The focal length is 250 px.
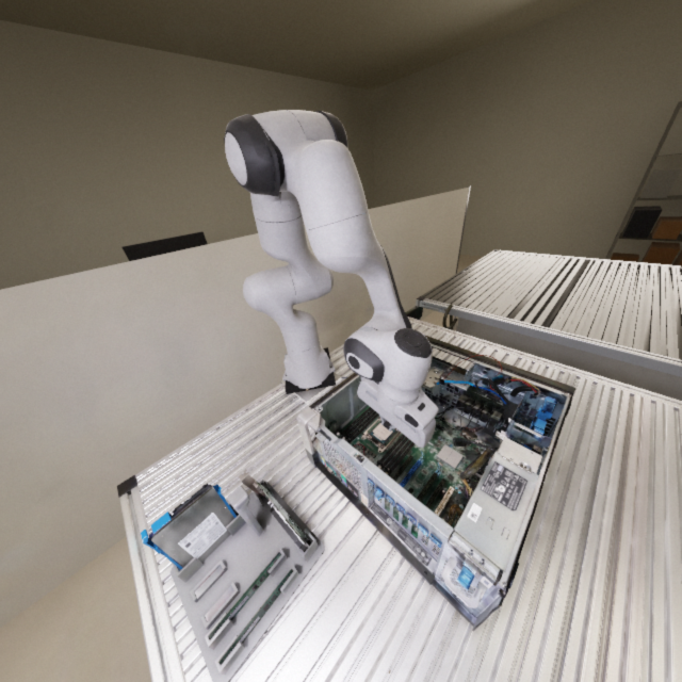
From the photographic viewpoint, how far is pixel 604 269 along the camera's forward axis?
1.500 metres

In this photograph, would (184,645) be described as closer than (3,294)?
Yes

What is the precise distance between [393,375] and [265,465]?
17.01 inches

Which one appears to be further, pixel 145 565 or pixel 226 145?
pixel 145 565

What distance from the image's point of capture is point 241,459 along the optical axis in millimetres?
664

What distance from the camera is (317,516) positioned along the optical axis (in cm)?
53.2

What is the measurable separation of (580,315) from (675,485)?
31.20 inches

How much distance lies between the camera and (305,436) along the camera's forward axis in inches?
22.24

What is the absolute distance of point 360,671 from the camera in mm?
358

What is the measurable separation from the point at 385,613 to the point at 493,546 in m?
0.237

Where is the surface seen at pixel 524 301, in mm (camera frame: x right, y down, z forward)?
(943, -205, 1268)

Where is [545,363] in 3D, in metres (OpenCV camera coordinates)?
(0.709, 0.080, 0.859)

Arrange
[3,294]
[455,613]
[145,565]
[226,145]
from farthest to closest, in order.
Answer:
[3,294] → [145,565] → [455,613] → [226,145]

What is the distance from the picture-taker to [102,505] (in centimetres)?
117.9

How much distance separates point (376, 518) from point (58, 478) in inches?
53.96

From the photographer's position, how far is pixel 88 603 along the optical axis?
1097 mm

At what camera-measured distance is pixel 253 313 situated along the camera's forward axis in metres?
1.392
